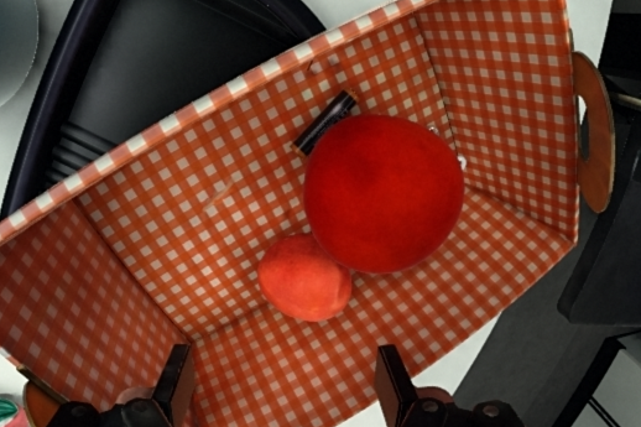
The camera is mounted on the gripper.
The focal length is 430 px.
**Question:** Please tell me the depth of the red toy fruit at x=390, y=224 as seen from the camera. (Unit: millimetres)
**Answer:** 167 mm

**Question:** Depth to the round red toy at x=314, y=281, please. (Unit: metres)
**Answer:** 0.209 m

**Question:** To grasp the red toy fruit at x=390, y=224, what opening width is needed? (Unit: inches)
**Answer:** 2.8 in

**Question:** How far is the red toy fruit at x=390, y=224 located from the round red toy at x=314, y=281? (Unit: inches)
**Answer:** 2.4 in

